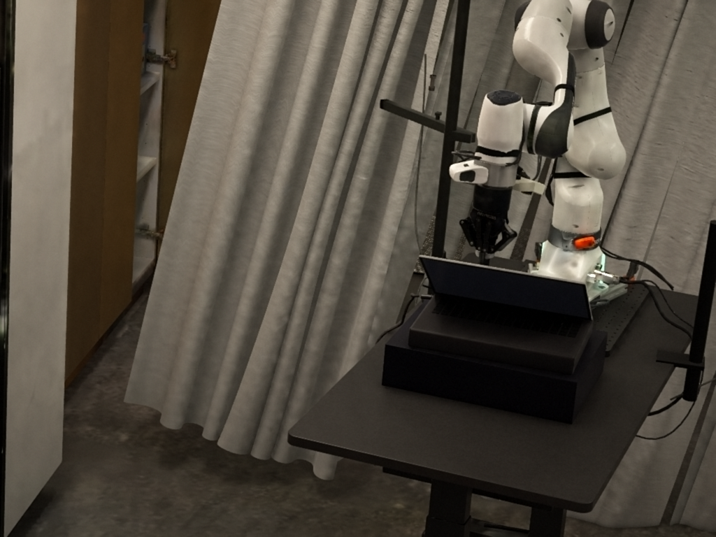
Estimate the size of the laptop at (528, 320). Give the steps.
Physical size ≈ 34.7 cm
Endpoints: (427, 303), (592, 331)
Size in the image = √((592 − 427)² + (331 − 303)²) = 167 px
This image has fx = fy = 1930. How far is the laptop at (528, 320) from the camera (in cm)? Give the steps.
Depth = focal length × physical size / size in the image = 1930 × 34.7 / 167 = 401.0 cm
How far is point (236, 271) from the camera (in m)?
5.113
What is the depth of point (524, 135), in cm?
380.7
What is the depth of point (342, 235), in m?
4.962
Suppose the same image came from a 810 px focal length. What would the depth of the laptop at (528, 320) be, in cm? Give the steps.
Depth = focal length × physical size / size in the image = 810 × 34.7 / 167 = 168.3 cm
